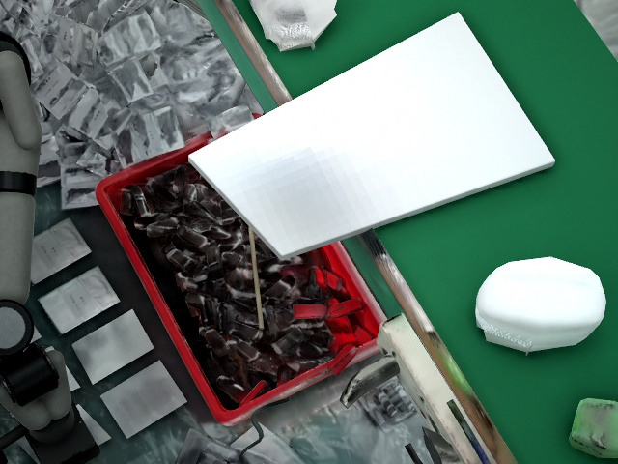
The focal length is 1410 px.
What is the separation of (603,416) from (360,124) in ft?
1.181

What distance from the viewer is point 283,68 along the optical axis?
1.408 meters

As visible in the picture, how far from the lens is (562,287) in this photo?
125.5 centimetres

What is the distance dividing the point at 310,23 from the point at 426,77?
12.6 cm

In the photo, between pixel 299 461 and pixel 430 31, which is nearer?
pixel 430 31

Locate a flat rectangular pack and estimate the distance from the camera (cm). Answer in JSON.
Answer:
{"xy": [106, 352], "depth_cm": 180.9}

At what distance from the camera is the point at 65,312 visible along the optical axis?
71.89 inches

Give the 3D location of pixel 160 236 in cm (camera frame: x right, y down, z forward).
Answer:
(-19.8, 0.6, 188.3)

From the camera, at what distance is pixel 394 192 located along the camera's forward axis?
4.410ft

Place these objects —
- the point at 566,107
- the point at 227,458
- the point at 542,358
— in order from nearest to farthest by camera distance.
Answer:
the point at 542,358, the point at 566,107, the point at 227,458

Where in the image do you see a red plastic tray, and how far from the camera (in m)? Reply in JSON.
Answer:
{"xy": [112, 203], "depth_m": 1.877}

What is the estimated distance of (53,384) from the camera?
156.6 centimetres

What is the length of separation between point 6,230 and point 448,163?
502 mm

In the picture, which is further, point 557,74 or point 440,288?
point 557,74

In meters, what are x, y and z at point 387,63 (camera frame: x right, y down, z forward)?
(0.078, -0.167, 1.396)

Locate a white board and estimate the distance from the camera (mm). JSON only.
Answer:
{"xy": [425, 145], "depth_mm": 1365}

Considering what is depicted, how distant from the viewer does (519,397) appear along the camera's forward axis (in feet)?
4.240

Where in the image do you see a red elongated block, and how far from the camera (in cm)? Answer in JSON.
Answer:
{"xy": [317, 312], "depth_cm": 180.9}

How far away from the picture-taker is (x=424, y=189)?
1347 mm

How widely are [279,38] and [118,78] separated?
522 millimetres

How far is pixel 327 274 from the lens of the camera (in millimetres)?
1843
